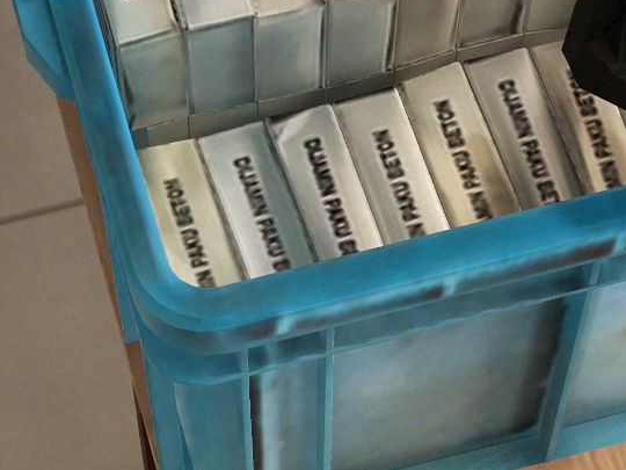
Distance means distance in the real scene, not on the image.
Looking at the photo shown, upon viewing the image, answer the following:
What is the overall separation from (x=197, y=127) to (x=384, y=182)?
0.08m

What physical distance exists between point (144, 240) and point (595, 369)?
0.806ft

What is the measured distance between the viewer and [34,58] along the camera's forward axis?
3.191ft

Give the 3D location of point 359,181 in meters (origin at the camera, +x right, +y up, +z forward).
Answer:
(0.017, 0.020, 1.042)

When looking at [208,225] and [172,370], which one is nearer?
[172,370]

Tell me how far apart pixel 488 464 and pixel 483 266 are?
9.44 inches

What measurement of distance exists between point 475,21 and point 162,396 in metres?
0.18

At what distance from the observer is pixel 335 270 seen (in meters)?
0.92

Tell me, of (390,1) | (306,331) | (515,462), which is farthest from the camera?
(515,462)

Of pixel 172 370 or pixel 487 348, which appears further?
pixel 487 348

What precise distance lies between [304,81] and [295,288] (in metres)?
0.15

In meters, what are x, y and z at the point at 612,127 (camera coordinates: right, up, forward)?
(0.112, 0.040, 1.048)

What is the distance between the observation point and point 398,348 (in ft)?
3.31

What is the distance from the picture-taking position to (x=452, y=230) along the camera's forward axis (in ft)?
3.03

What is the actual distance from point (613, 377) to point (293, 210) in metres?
0.16

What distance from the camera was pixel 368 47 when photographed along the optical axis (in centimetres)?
103.4

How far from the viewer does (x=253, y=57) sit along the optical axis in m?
1.02

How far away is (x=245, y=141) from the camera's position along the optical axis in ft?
3.43

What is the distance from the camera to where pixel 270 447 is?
107.4 centimetres

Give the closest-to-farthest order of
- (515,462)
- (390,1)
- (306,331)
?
(306,331)
(390,1)
(515,462)

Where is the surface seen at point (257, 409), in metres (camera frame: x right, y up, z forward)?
(-0.020, -0.064, 1.029)

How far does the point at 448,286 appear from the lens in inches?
36.68
